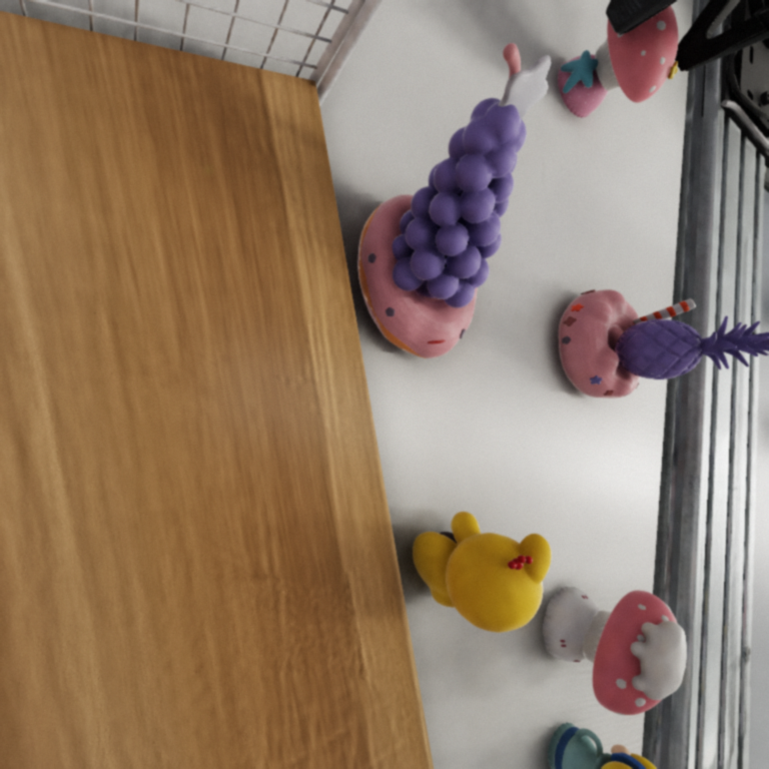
(1) Tell me the actual length of the yellow toy @ (x=478, y=565).
[1] 2.1 in
[2] 5.8 in
[3] 3.5 in
[4] 1.2 in
Solution: [1] 2.1 in
(2) Measured side to side, is the yellow toy @ (x=478, y=565) larger than 0.65 in?
[1] No
[2] Yes
Solution: [2] Yes
(3) What's the depth of the yellow toy @ (x=478, y=565) in this frame?
[1] 12.8 in
[2] 1.4 in
[3] 2.9 in
[4] 6.1 in
Solution: [4] 6.1 in
